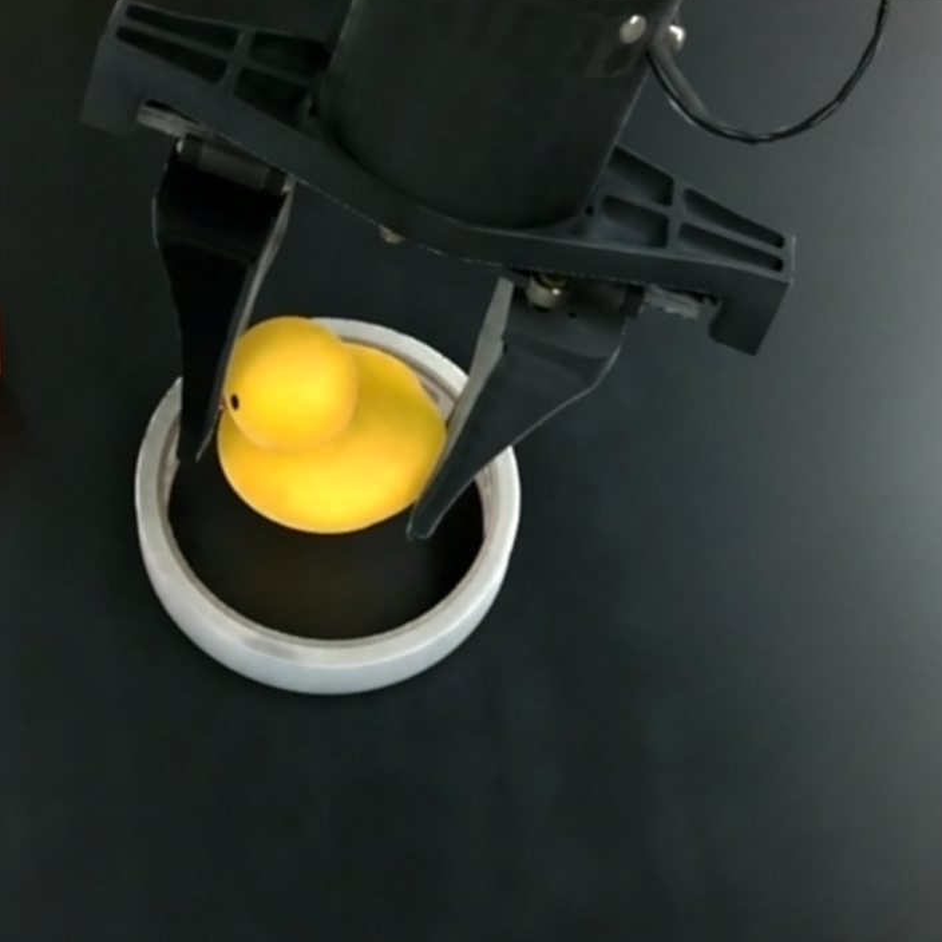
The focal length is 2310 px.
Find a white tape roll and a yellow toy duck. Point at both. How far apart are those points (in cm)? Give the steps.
White tape roll: at (412, 654), depth ≈ 52.4 cm
Yellow toy duck: at (325, 442), depth ≈ 48.8 cm
Gap in the image plane ≈ 5.0 cm
Depth gap = 52.4 - 48.8 = 3.6 cm
Total distance = √(gap in the image plane² + depth gap²) = √(5.0² + 3.6²) = 6.2 cm
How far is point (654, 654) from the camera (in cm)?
54.5
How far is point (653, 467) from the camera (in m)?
0.563
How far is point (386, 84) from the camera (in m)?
0.422
